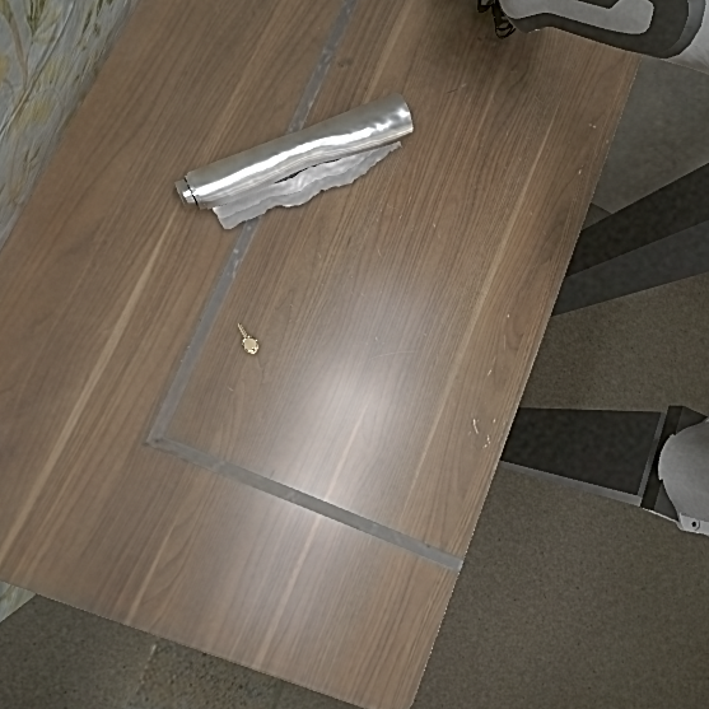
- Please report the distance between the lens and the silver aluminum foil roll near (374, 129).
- 65.9 centimetres
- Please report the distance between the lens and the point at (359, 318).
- 68.0 centimetres
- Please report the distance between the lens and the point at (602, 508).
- 168.7 centimetres
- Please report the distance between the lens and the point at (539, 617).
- 160.4 centimetres
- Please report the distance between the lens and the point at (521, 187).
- 74.9 centimetres
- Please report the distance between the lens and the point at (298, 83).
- 69.5 centimetres
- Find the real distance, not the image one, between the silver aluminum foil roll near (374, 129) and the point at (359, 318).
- 26.4 centimetres
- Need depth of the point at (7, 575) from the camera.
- 56.6 centimetres
